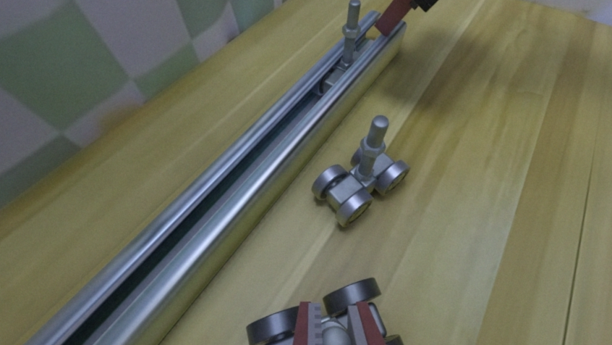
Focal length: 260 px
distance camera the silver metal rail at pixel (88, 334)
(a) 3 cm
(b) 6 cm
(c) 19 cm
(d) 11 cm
c
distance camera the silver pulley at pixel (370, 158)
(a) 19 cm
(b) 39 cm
a
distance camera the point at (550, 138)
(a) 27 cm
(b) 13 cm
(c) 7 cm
a
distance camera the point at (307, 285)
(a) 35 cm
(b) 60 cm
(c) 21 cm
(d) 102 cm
c
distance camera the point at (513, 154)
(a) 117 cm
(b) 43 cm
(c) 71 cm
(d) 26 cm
d
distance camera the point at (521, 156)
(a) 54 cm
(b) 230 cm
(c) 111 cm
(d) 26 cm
d
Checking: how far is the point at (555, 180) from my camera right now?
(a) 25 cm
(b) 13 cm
a
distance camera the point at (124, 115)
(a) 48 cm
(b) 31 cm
b
